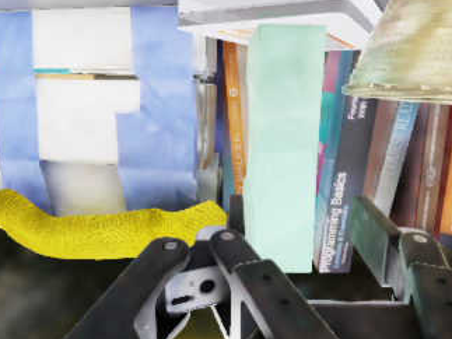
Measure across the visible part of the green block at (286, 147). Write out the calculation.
True size ≈ 4.2 cm
Endpoints: (247, 145), (317, 149)
Size in the image = √((317 − 247)² + (149 − 145)²) = 70 px
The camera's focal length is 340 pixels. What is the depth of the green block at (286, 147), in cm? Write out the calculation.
Depth = focal length × true size ÷ size in the image = 340 × 4.2 ÷ 70 = 20.4 cm
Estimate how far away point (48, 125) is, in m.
0.286
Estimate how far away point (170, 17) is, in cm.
24.8
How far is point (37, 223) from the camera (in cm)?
25.8
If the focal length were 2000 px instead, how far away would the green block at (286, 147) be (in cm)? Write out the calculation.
Depth = focal length × true size ÷ size in the image = 2000 × 4.2 ÷ 70 = 120.0 cm
